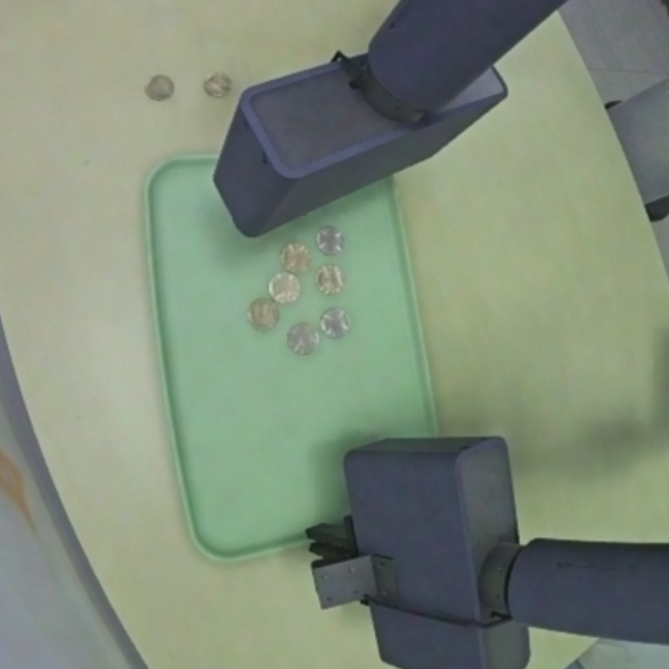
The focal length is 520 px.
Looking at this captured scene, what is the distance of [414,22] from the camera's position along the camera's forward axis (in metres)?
0.162

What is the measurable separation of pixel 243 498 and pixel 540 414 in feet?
0.937

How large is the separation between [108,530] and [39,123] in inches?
11.66

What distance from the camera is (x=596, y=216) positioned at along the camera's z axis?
1.733 feet

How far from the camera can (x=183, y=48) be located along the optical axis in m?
0.368

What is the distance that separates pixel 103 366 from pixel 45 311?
0.056 metres

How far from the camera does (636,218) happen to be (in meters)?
0.561

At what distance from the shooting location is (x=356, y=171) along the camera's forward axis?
248 mm

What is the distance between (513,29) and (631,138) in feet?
1.962

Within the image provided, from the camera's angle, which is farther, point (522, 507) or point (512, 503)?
point (522, 507)

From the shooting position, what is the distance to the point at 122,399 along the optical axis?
33.1cm

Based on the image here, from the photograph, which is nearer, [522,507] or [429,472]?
[429,472]

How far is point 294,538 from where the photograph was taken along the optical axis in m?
0.358

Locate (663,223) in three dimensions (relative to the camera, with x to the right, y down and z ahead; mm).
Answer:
(1345, -438, 1777)

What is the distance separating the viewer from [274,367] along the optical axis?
371mm

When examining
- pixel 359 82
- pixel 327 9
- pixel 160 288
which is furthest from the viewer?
pixel 327 9

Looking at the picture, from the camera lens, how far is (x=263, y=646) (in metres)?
0.344

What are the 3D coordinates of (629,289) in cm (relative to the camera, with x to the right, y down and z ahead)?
(34.8, -4.8, 53.7)

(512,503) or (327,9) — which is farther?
(327,9)

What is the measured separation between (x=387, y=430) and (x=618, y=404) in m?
0.292

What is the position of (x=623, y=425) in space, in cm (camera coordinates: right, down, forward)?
(32.0, 10.8, 50.8)

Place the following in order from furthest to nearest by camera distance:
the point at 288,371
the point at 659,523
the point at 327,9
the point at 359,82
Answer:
the point at 659,523 > the point at 327,9 > the point at 288,371 > the point at 359,82

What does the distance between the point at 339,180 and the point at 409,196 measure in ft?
0.659
